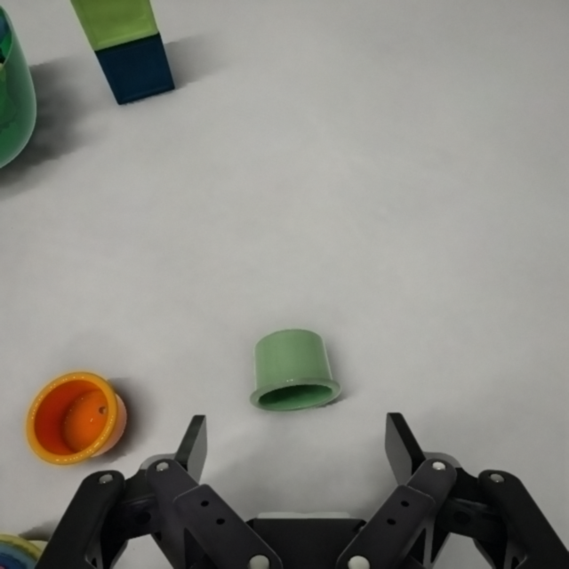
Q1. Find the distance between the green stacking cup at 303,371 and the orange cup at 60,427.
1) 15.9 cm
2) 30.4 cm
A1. 1

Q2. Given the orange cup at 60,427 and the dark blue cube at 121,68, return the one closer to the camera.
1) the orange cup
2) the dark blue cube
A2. 1

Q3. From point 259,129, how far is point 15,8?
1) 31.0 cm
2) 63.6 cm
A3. 1

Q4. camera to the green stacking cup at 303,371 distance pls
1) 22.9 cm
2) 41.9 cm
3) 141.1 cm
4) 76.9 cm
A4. 1

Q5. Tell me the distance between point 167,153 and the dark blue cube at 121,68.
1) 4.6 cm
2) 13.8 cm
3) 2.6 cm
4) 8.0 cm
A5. 4

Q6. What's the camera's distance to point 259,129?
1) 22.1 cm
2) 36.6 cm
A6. 2

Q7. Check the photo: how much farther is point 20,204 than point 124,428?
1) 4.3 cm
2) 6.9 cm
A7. 2

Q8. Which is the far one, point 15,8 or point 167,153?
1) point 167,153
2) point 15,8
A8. 2

